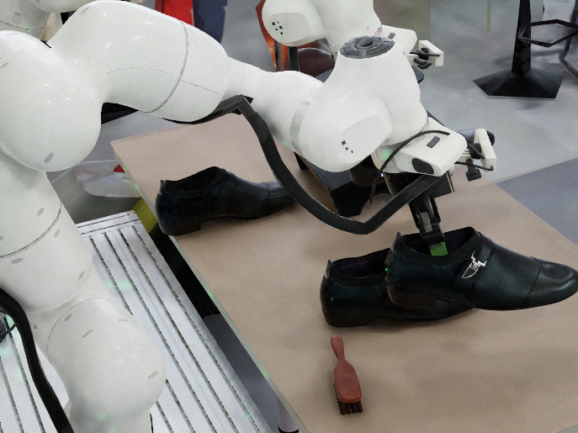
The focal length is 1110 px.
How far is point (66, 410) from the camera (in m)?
1.366
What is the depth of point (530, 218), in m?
1.977
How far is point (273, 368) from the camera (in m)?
1.635
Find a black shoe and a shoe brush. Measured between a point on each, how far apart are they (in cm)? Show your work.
Black shoe: pixel (172, 210), depth ≈ 195.6 cm
Shoe brush: pixel (352, 388), depth ≈ 153.6 cm
Offset across the image ≈ 39.0 cm
Depth offset = 195.6 - 153.6 = 42.0 cm
Distance = sqrt(offset across the image^2 + depth offset^2) = sqrt(39.0^2 + 42.0^2) = 57.3 cm
